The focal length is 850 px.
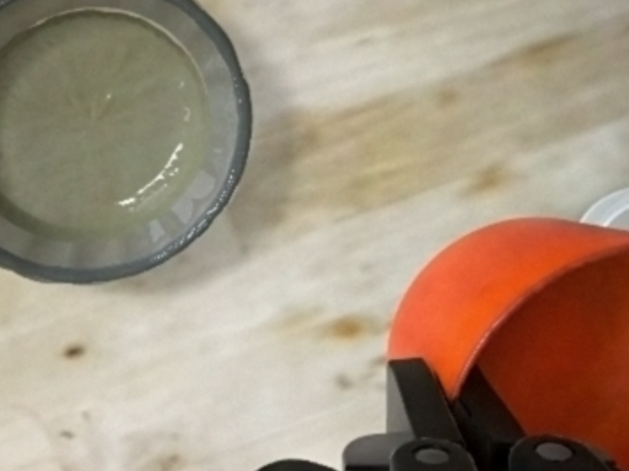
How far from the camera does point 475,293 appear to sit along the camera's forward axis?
0.16 m

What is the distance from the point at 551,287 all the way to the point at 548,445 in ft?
0.27

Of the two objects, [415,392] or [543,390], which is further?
[543,390]

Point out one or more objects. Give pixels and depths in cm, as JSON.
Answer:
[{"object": "small dish", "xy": [2, 165], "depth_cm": 25.9}]

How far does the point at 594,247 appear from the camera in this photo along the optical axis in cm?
14.9

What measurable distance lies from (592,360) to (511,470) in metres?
0.09

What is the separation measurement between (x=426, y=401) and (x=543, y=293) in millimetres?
66

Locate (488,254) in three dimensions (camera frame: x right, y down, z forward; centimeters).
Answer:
(3.4, 0.4, 17.0)

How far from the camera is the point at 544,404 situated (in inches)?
8.10

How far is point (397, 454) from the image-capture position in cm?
12.1

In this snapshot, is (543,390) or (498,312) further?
(543,390)

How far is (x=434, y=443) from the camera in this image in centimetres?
12.4

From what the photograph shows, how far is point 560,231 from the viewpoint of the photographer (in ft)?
0.55

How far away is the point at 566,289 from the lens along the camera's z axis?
0.20 meters

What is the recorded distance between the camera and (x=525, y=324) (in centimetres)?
20.0

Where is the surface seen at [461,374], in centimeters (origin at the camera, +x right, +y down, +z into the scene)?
(2.5, 2.4, 14.6)

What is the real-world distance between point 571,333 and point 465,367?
6.6 centimetres
